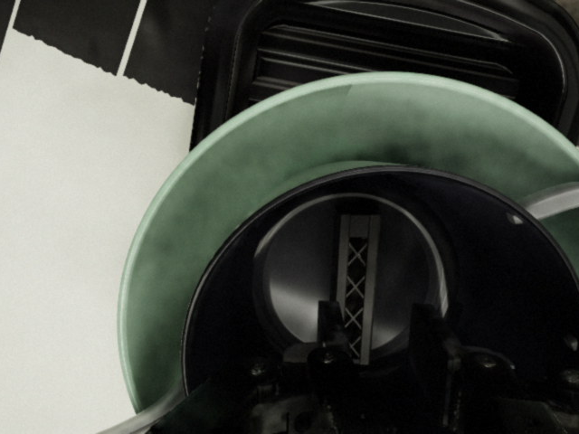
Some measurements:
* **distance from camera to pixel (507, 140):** 6.3 in
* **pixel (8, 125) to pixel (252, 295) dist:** 5.4 in
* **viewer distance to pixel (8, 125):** 8.5 in
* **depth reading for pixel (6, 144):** 8.6 in
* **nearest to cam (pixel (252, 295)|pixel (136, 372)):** pixel (136, 372)
